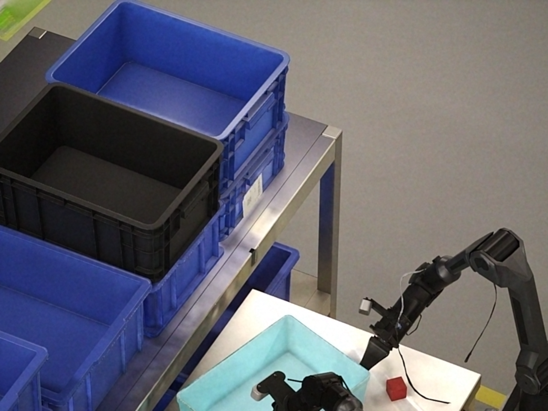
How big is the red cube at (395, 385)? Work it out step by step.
Physical span ≈ 4.6 cm
Endpoints: (393, 378), (399, 399)
Span in the image = √((399 - 393)² + (399 - 378)²) = 22 px
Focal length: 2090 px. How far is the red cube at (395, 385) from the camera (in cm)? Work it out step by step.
Distance = focal length × physical span / span in the image = 2090 × 4.6 / 22 = 437.0 cm
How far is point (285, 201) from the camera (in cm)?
460.8
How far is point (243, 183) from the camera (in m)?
4.499
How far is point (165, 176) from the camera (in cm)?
440.5
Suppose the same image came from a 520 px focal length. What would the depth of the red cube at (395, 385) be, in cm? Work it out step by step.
Distance = focal length × physical span / span in the image = 520 × 4.6 / 22 = 108.7 cm
